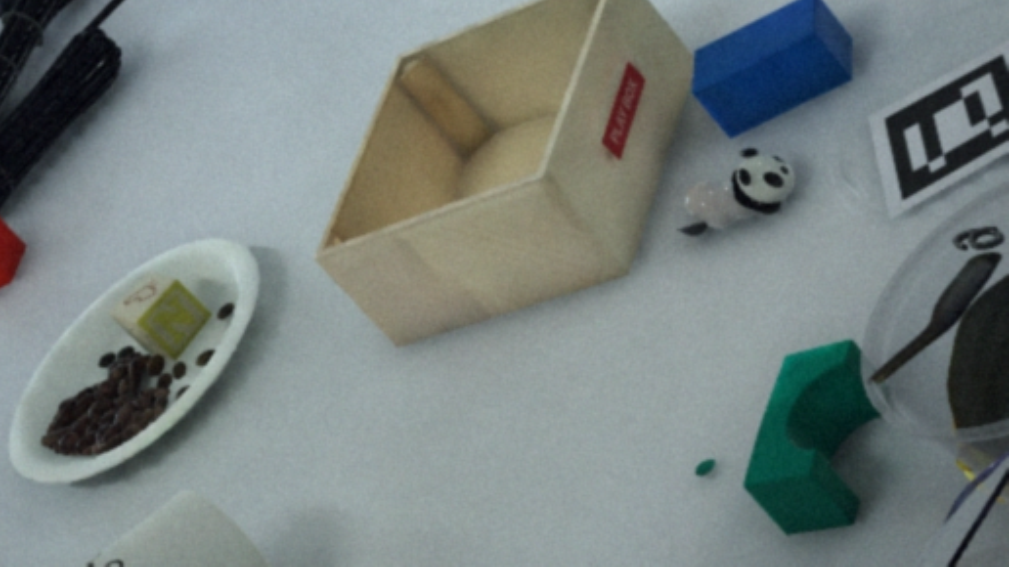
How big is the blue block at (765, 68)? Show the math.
True span ~ 6.8 cm
Edges: (700, 101), (845, 29)
Span in pixels = sqrt((845 - 700)**2 + (101 - 29)**2) = 162 px
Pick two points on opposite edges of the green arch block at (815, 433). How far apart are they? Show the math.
True span ~ 7.0 cm
Edges: (791, 533), (838, 342)
Span in pixels = sqrt((838 - 791)**2 + (533 - 342)**2) = 197 px
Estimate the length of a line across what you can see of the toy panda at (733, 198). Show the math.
True span ~ 5.2 cm
Edges: (686, 234), (785, 161)
Span in pixels = sqrt((785 - 686)**2 + (234 - 161)**2) = 123 px
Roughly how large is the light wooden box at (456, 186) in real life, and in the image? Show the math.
True span ~ 17.4 cm
Edges: (318, 244), (687, 92)
Span in pixels = sqrt((687 - 318)**2 + (244 - 92)**2) = 399 px
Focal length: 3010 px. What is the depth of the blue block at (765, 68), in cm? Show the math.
Distance from the camera = focal length * true span / span in pixels = 3010 * 6.8 / 162 = 126.3 cm
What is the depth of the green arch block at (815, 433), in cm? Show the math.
Distance from the camera = focal length * true span / span in pixels = 3010 * 7.0 / 197 = 107.0 cm
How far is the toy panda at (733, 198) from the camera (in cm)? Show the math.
Distance from the camera = focal length * true span / span in pixels = 3010 * 5.2 / 123 = 127.3 cm
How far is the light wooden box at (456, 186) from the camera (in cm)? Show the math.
Distance from the camera = focal length * true span / span in pixels = 3010 * 17.4 / 399 = 131.3 cm
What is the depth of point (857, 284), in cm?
114.5
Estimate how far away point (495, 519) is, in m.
1.19
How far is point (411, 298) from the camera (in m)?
1.30
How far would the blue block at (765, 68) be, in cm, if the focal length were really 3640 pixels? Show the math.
Distance from the camera = focal length * true span / span in pixels = 3640 * 6.8 / 162 = 152.8 cm
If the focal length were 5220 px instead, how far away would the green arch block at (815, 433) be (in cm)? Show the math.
Distance from the camera = focal length * true span / span in pixels = 5220 * 7.0 / 197 = 185.5 cm
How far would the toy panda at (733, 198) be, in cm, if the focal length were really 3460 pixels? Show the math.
Distance from the camera = focal length * true span / span in pixels = 3460 * 5.2 / 123 = 146.3 cm
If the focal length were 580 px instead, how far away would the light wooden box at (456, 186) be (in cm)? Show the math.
Distance from the camera = focal length * true span / span in pixels = 580 * 17.4 / 399 = 25.3 cm
